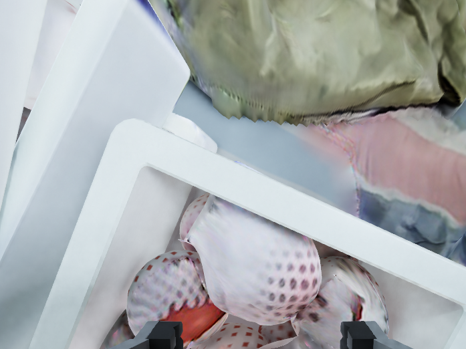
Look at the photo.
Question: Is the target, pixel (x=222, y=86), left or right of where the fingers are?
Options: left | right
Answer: left

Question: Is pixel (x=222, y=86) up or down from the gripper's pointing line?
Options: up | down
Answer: up

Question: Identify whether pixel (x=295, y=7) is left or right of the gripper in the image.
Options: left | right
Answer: right

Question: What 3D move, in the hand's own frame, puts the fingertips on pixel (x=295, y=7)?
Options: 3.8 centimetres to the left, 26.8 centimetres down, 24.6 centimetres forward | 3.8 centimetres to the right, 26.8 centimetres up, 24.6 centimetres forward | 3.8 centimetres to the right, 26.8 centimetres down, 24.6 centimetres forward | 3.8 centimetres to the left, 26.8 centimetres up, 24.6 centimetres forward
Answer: 3.8 centimetres to the right, 26.8 centimetres up, 24.6 centimetres forward

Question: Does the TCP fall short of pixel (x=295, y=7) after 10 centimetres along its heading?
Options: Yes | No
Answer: Yes

